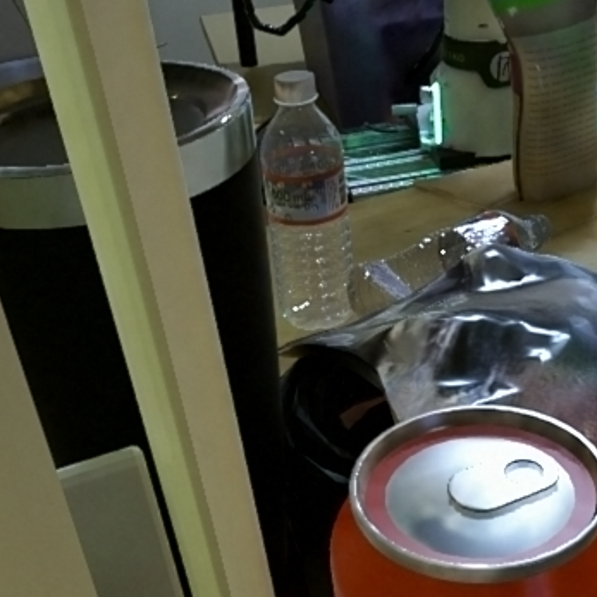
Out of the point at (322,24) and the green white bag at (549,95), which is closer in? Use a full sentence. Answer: Between the point at (322,24) and the green white bag at (549,95), the one that comes first in depth is the green white bag at (549,95).
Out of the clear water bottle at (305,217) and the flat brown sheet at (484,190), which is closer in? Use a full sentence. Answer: Between the clear water bottle at (305,217) and the flat brown sheet at (484,190), the one that comes first in depth is the clear water bottle.
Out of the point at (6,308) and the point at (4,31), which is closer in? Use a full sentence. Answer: Between the point at (6,308) and the point at (4,31), the one that comes first in depth is the point at (6,308).
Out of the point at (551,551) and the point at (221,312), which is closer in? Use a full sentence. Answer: Between the point at (551,551) and the point at (221,312), the one that comes first in depth is the point at (551,551).
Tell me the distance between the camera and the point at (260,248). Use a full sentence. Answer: The depth of the point at (260,248) is 28.7 cm.
